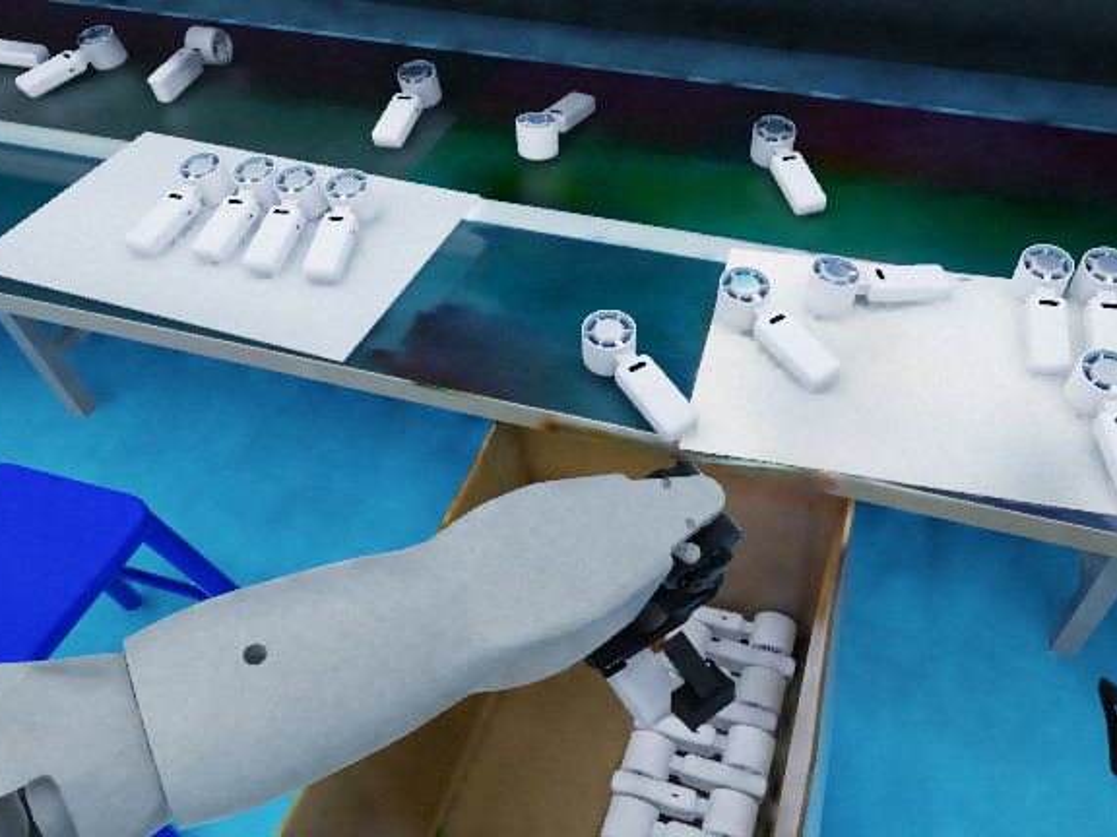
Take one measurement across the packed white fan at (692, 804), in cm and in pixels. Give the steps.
True size: about 16.9 cm
Edge pixels: (611, 784), (756, 820)
Apparent size = sqrt((756 - 611)^2 + (820 - 784)^2) = 149 px
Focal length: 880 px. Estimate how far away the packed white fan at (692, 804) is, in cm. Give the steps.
Distance from the camera = focal length * true size / apparent size = 880 * 16.9 / 149 = 99.8 cm
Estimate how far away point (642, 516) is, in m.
0.53
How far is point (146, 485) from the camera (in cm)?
176.6
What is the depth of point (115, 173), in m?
1.24
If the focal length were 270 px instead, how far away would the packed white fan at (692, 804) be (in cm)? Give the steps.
Distance from the camera = focal length * true size / apparent size = 270 * 16.9 / 149 = 30.6 cm
